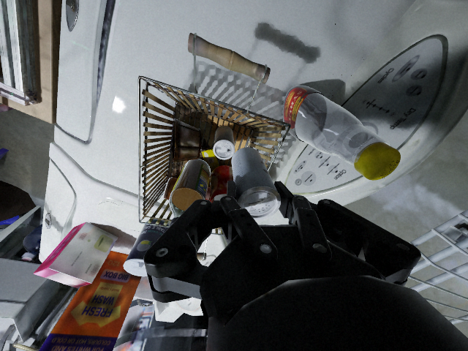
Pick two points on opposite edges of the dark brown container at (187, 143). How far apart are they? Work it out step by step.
Physical span ≈ 7.3 cm
Edges: (187, 124), (187, 160)
Apparent span = 160 − 124 = 36 px
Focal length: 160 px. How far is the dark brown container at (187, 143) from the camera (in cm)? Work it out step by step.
Depth = focal length × physical span / apparent span = 160 × 7.3 / 36 = 32.4 cm
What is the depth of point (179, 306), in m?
0.678
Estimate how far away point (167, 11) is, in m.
0.273
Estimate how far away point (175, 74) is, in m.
0.323
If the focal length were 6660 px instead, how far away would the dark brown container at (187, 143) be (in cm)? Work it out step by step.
Depth = focal length × physical span / apparent span = 6660 × 7.3 / 36 = 1350.5 cm
